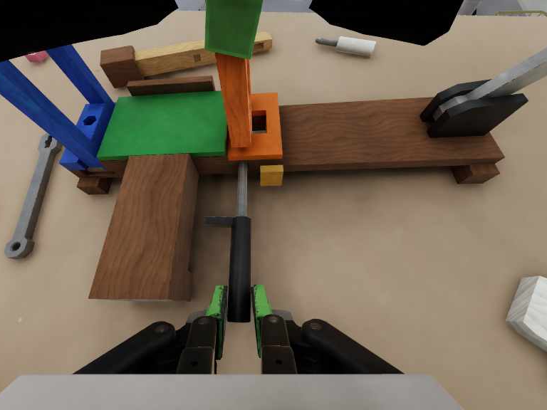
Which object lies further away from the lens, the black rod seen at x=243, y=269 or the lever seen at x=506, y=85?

the lever

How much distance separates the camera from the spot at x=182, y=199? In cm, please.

15.6 cm

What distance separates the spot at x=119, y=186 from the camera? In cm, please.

21.0 cm

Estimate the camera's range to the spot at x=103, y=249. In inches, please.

5.3 in

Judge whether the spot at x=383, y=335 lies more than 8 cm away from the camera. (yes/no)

yes

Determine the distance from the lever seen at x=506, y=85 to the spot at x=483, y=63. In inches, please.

6.9 in

